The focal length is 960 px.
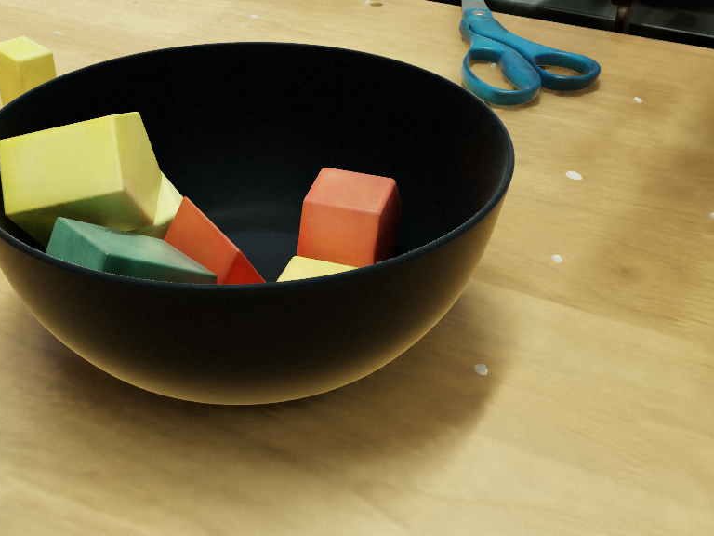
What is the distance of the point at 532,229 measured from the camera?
15.40 inches

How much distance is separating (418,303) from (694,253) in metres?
0.16

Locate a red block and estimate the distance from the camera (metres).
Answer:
(369, 217), 0.322 metres

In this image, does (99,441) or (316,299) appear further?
(99,441)

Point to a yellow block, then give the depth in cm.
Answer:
(59, 183), 30.0 cm

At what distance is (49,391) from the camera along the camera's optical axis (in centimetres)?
30.2

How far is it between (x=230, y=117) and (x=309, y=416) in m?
0.14

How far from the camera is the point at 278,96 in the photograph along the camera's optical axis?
383 mm

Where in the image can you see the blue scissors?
(488,30)

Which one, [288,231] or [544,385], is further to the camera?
[288,231]

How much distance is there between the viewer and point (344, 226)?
325mm

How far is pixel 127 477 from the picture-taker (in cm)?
27.1

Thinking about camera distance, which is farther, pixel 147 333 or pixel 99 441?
pixel 99 441

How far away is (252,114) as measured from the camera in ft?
1.26

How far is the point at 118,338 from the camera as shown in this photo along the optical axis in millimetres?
253

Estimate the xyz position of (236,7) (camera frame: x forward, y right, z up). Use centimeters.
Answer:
(61.7, -7.8, 16.8)

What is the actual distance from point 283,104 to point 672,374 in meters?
0.18

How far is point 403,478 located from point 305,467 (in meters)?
0.03

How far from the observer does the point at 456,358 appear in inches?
12.59

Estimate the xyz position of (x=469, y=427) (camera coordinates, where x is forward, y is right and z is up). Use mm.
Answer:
(292, 34, -49)
